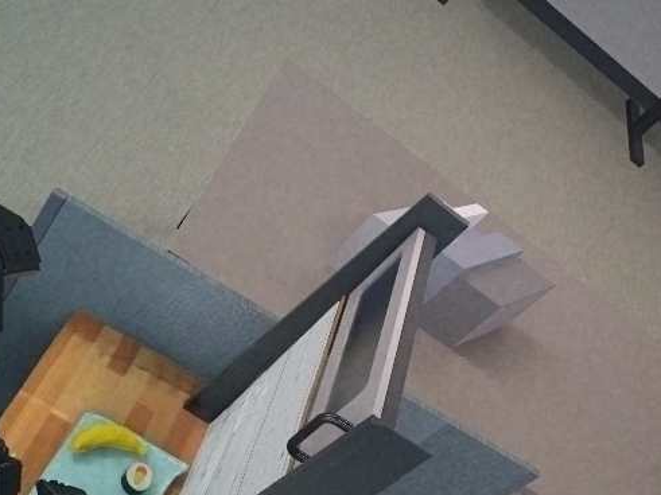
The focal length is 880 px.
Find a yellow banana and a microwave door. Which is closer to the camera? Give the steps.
Yellow banana: at (98, 433), depth ≈ 110.2 cm
Microwave door: at (368, 332), depth ≈ 91.2 cm
Depths: 91.2 < 110.2
Answer: microwave door
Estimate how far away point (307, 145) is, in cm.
178.0
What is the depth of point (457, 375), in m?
1.644
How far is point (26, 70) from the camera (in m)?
2.216
